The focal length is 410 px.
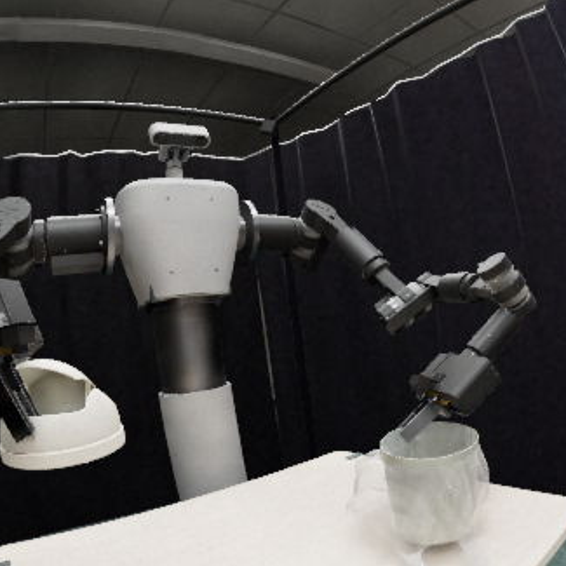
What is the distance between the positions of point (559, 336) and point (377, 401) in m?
1.09

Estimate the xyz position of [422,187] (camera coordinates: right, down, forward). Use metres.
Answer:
(0.654, -0.476, 1.846)

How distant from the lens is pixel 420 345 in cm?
189.9

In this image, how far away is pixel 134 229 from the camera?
0.85 meters

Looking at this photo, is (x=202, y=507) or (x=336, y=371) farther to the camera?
(x=336, y=371)

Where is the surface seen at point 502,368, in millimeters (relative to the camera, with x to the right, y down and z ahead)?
(938, 347, 1534)

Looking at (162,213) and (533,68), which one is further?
(533,68)

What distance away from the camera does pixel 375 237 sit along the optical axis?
2.14 meters

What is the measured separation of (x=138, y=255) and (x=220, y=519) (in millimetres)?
561

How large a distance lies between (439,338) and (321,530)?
4.792 ft

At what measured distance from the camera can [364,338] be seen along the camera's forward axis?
7.073 feet

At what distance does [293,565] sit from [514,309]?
509mm

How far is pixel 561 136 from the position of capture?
1.22 metres

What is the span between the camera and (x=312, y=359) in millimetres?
2411

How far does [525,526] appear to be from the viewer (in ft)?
1.33

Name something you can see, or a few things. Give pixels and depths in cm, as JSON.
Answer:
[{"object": "clear plastic bag", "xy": [417, 500], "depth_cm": 40.4}]

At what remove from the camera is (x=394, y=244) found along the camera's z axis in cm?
203.7

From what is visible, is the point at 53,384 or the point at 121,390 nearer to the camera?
the point at 53,384
